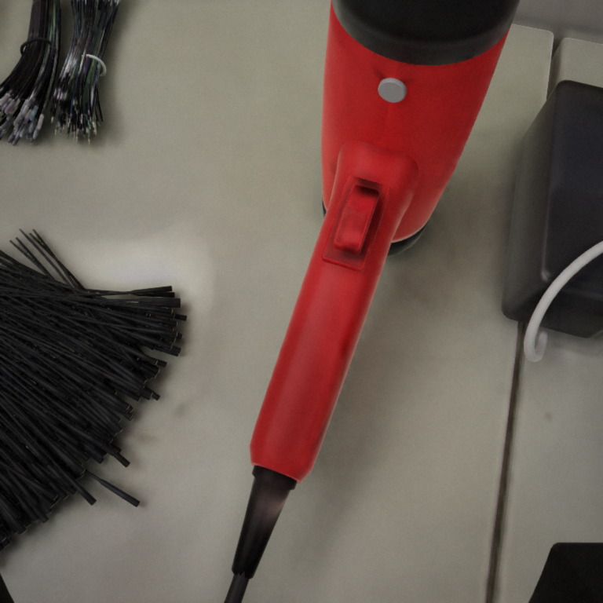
The black cord at [237, 590] and the red heat gun at [425, 85]: distance? Measure in cm. Return JSON. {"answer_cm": 19.9}
The spot at [434, 77] and the spot at [226, 75]: distance? Measure in cm. Return JSON. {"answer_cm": 21.8}
The spot at [12, 291] and the spot at [170, 236]: distance? Measure in cm. Return JSON. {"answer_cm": 8.9}
The spot at [202, 279] and the spot at [466, 527]: distance? Measure in cm. Return JSON. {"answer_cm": 18.5}
how much farther is the spot at [466, 527] compared to the black cord at [237, 590]
Measure in cm. Return JSON. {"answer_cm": 4.6}
I wonder if the red heat gun at [425, 85] is further away from the camera than the spot at [226, 75]. Return JSON. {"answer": false}
